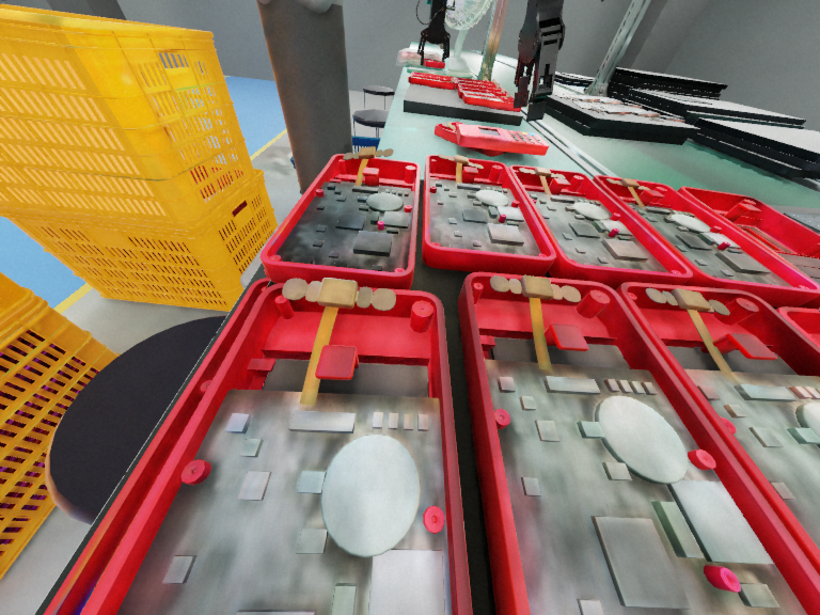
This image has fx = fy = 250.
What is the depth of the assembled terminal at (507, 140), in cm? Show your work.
Actual size ≈ 12.7 cm
Edge pixels: (457, 134), (548, 145)
Size in pixels = √((548 − 457)² + (145 − 134)²) = 92 px
Distance from the camera = focal length × actual size ÷ size in pixels = 250 × 12.7 ÷ 92 = 34.5 cm
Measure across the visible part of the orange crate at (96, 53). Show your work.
Actual size ≈ 47.7 cm
Edge pixels: (116, 219), (134, 21)
Size in pixels = √((134 − 116)² + (219 − 21)²) = 199 px
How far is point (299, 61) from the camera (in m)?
0.519
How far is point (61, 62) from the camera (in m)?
0.487
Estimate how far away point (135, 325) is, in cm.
96.7
